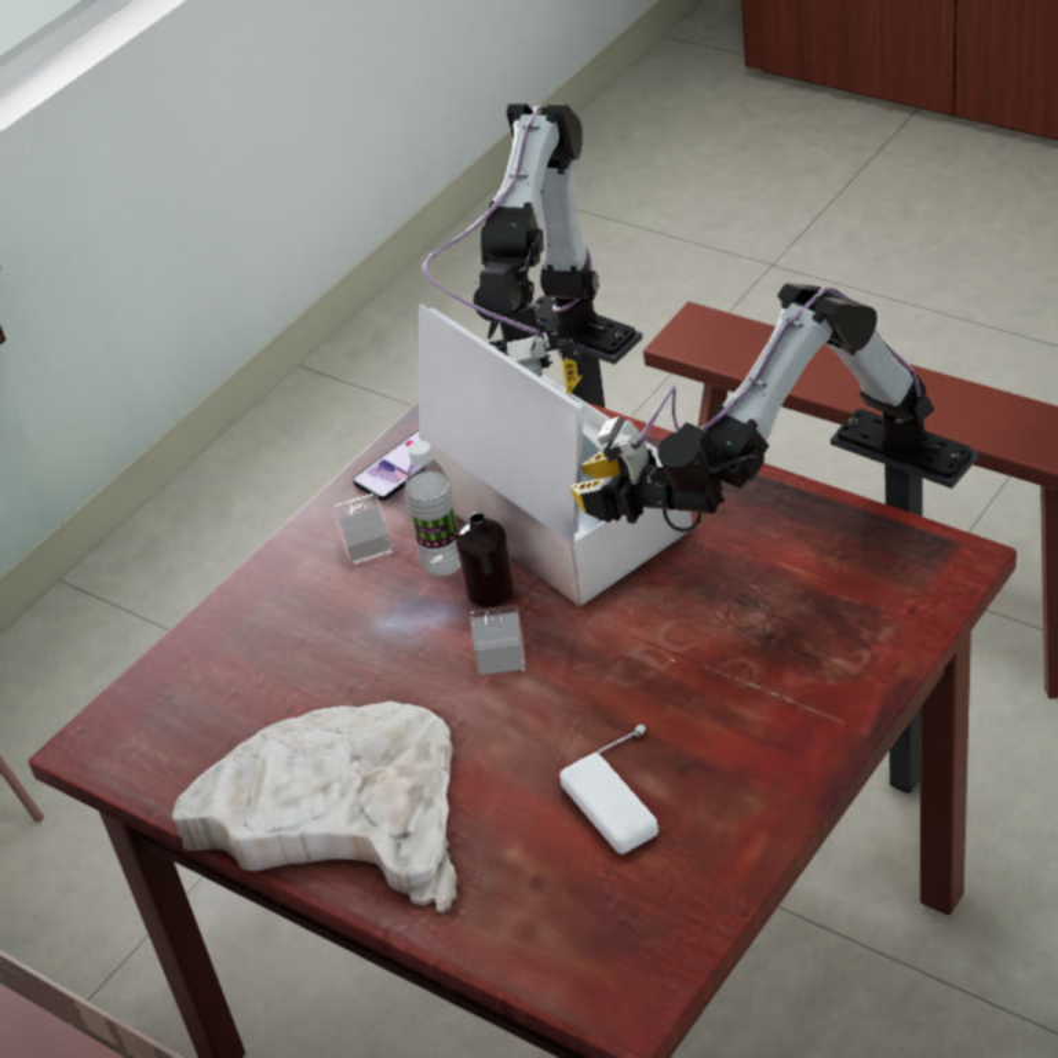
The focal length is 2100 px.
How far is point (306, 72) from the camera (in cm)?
454.7
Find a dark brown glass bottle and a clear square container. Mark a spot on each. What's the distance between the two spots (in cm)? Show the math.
Dark brown glass bottle: at (480, 587), depth ≈ 302.1 cm
Clear square container: at (486, 624), depth ≈ 292.1 cm
Gap in the image plane ≈ 5.0 cm
Depth gap = 302.1 - 292.1 = 10.0 cm
Total distance = √(gap in the image plane² + depth gap²) = √(5.0² + 10.0²) = 11.2 cm
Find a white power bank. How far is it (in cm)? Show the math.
Position in the image: (633, 828)
Edge pixels: (589, 819), (628, 787)
Apparent size = √((628 - 589)² + (819 - 787)²) = 50 px
Physical size ≈ 6.5 cm
Distance from the camera = focal length · physical size / apparent size = 2100 · 6.5 / 50 = 273.0 cm
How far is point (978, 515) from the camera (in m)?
4.194
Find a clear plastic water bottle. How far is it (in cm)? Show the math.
Position in the image: (434, 553)
Edge pixels: (413, 522), (454, 514)
Apparent size = √((454 - 413)² + (522 - 514)²) = 42 px
Physical size ≈ 6.0 cm
Distance from the camera = focal length · physical size / apparent size = 2100 · 6.0 / 42 = 300.0 cm
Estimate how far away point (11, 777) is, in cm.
386.7
